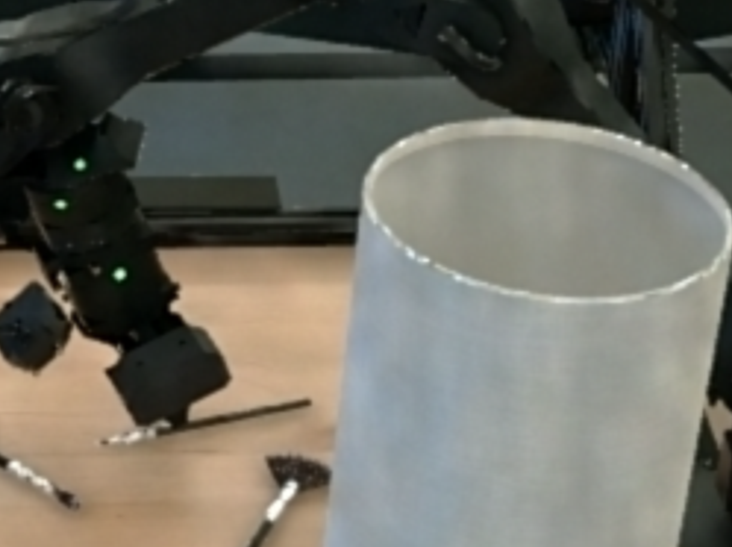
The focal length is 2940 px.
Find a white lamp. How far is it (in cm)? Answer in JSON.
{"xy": [524, 245], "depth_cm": 134.1}
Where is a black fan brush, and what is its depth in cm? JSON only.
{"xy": [295, 472], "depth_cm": 176.0}
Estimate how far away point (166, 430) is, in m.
1.796
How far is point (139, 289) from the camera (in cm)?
170.2
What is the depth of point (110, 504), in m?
1.741
